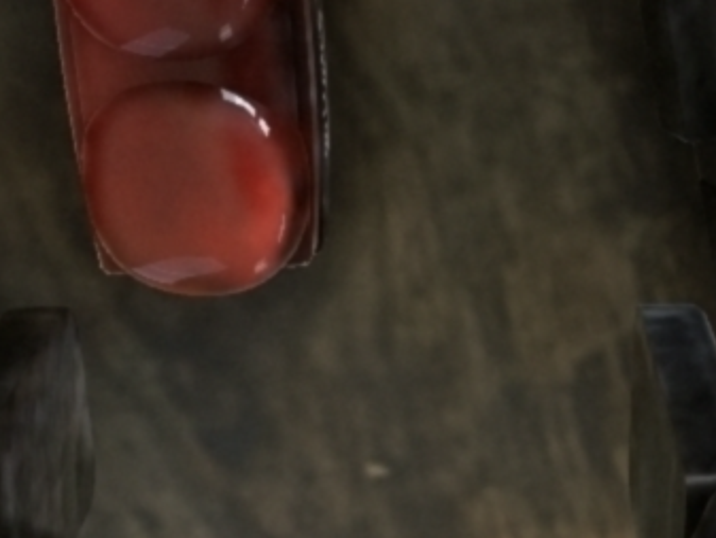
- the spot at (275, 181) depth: 19.1 cm
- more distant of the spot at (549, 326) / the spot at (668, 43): the spot at (549, 326)
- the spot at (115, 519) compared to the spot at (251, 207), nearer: the spot at (251, 207)
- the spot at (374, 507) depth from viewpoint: 25.1 cm
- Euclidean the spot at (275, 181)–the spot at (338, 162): 4.0 cm
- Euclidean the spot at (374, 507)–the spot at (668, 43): 9.8 cm
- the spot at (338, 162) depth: 23.0 cm
